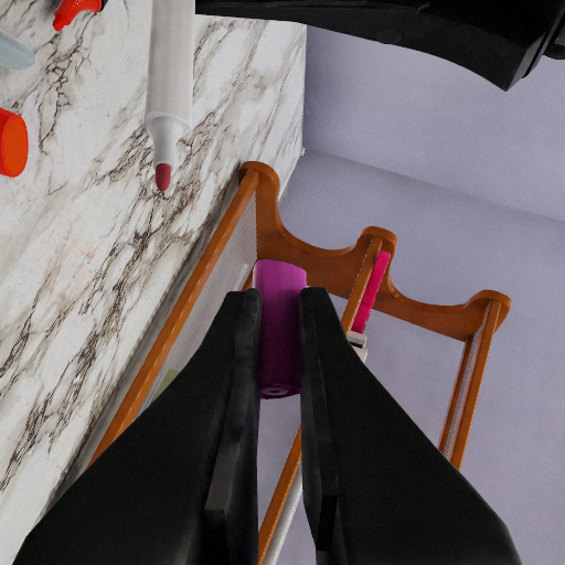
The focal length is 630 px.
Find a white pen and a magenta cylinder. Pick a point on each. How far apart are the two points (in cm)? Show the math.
White pen: at (166, 87), depth: about 16.9 cm
Magenta cylinder: at (280, 319), depth: about 14.1 cm
Gap across the image: about 6.8 cm
Depth gap = 16.9 - 14.1 = 2.8 cm
Straight-line distance = sqrt(gap across the image^2 + depth gap^2) = sqrt(6.8^2 + 2.8^2) = 7.4 cm
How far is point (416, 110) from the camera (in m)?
0.819
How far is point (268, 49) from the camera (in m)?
0.601
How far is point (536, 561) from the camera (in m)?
0.707
